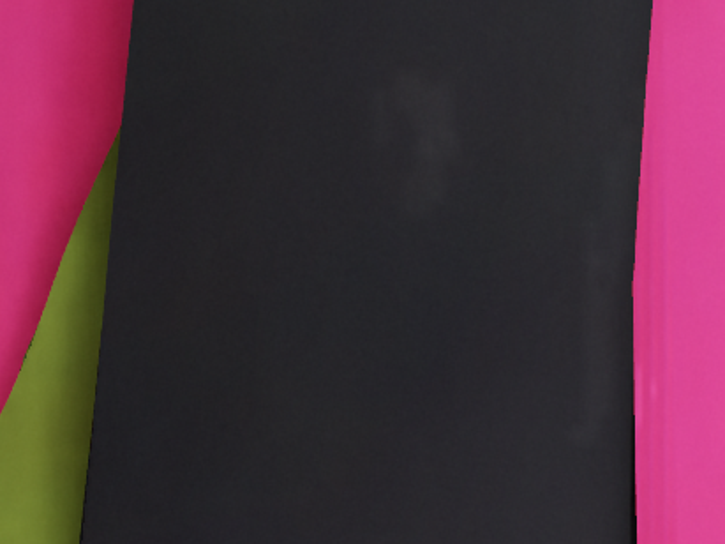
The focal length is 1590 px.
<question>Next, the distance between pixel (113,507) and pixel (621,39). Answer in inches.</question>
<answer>About 3.2 in, straight-line.</answer>
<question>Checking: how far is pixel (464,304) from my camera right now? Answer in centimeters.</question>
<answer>18.6 cm or so.</answer>
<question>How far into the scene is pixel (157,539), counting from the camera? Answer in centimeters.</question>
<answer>About 19.2 cm.</answer>
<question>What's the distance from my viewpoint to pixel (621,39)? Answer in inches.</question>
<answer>The camera is 7.3 in from pixel (621,39).</answer>
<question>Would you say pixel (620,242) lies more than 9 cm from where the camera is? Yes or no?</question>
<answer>yes</answer>
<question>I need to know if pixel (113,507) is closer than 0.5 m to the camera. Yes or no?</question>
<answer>yes</answer>
